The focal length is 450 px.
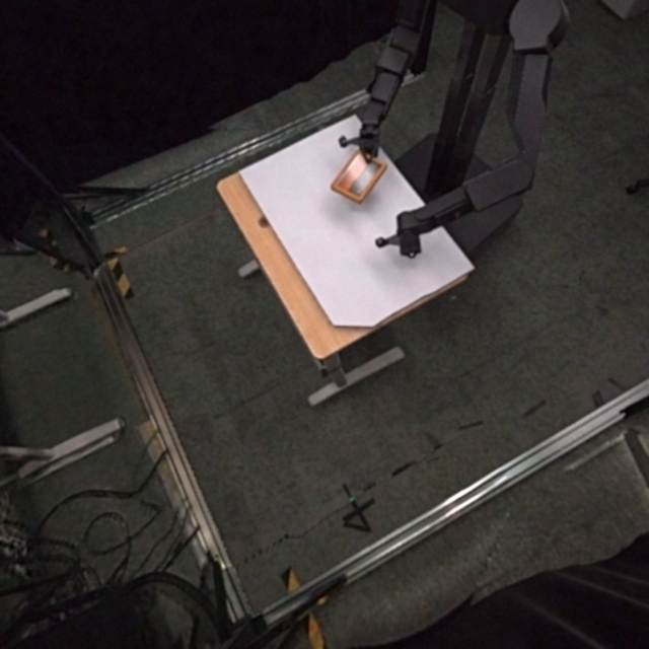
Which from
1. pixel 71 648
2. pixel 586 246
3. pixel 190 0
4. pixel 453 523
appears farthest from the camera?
pixel 586 246

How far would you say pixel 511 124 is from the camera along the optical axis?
1.208m

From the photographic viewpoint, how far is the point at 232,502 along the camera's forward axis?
78.00 inches

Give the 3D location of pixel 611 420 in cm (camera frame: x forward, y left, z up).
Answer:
(195.5, -125.7, -41.9)

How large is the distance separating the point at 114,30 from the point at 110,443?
1879 mm

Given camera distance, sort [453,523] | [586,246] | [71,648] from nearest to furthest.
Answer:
[71,648] < [453,523] < [586,246]

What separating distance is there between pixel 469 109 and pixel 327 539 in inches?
70.38

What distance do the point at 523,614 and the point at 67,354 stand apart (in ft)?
7.412

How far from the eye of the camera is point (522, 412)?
2.030 m

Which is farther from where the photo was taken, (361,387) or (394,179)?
(361,387)

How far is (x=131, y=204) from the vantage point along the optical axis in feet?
8.231

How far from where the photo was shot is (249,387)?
2151 mm

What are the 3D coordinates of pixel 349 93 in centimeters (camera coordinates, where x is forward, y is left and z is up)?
(272.7, -15.1, 140.6)

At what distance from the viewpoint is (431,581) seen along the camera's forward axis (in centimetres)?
182.9

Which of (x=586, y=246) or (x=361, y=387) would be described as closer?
(x=361, y=387)

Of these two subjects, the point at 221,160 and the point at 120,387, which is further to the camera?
the point at 221,160

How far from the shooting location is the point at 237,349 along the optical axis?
222.0 cm

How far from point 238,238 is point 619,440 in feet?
6.776

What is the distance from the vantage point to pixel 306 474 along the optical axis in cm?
200.1

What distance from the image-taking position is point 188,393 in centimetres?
216.0

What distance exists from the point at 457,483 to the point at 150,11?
98.38 inches

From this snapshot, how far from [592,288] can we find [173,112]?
2410 millimetres

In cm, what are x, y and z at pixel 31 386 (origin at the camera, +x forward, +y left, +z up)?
(222.5, 145.5, -31.0)
